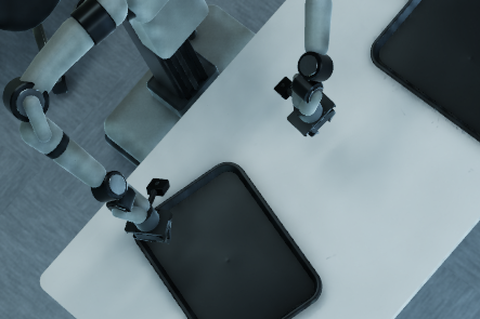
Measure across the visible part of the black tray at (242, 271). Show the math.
Actual size ~ 30.9 cm
Edge pixels: (173, 297), (281, 222)
Size in the image = sqrt((281 - 173)**2 + (297 - 222)**2) = 131 px
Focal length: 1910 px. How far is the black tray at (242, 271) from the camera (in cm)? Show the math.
Distance = focal length * actual size / size in the image = 1910 * 30.9 / 131 = 450.5 cm
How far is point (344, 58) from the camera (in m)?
4.595
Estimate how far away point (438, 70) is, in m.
4.545
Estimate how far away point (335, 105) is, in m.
4.378
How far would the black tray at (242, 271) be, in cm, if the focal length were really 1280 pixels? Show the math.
Distance = focal length * actual size / size in the image = 1280 * 30.9 / 131 = 301.9 cm
